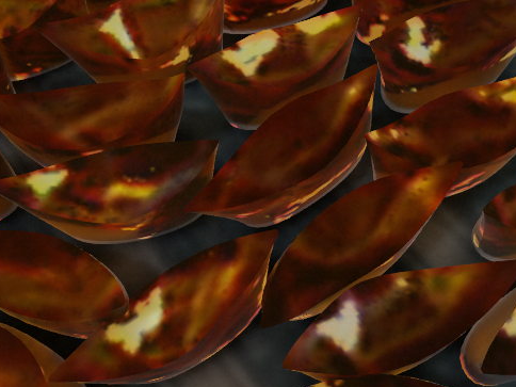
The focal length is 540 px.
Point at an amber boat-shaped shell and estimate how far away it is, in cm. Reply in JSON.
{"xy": [180, 311], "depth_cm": 13.5}
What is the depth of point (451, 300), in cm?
12.8
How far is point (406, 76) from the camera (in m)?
0.16
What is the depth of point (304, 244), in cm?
13.7
